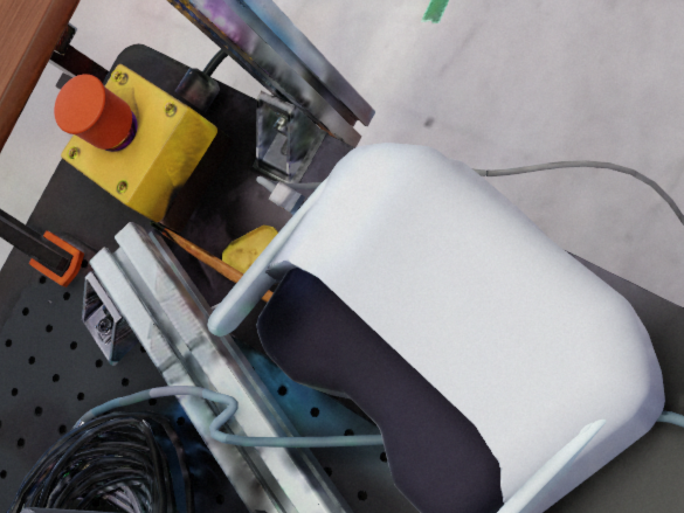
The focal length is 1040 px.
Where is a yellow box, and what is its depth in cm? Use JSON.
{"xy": [143, 163], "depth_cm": 64.2}
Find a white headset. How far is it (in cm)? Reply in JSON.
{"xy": [495, 430], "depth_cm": 46.5}
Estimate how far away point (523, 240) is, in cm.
48.0
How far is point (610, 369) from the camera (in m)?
0.449
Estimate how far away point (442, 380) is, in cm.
48.1
